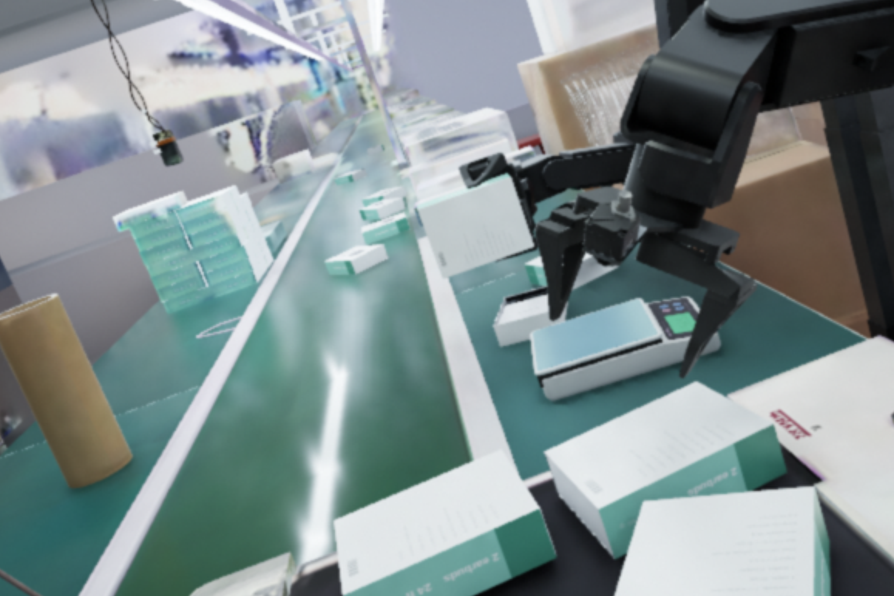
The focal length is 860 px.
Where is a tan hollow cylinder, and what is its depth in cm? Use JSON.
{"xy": [59, 377], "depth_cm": 117.3}
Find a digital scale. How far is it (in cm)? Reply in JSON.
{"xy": [627, 345], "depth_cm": 94.8}
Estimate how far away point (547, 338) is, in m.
1.048
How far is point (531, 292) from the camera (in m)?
1.292
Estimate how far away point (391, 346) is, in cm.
137.2
